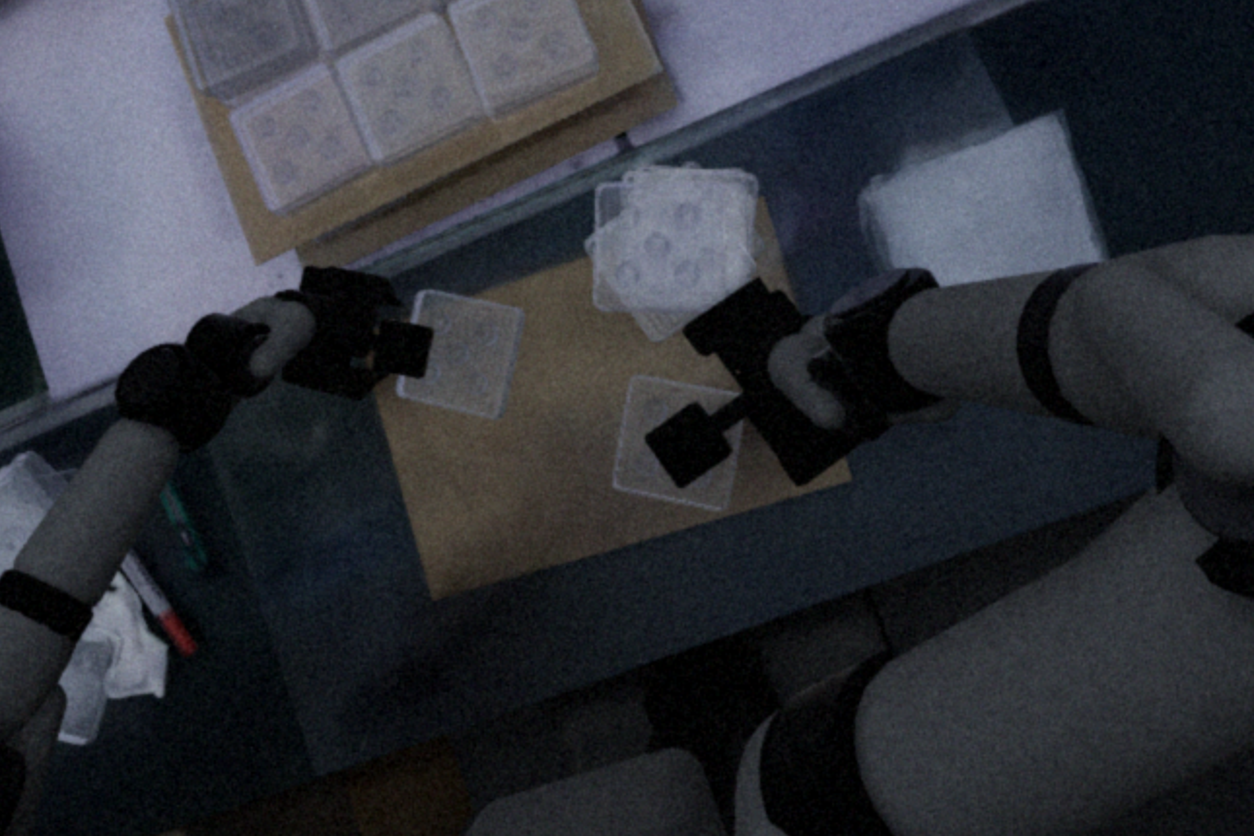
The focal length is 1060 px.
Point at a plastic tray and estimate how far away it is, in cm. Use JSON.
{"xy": [673, 265], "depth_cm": 82.6}
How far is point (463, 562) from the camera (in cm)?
96.5
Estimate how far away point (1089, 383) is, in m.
0.374
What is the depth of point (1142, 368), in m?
0.305
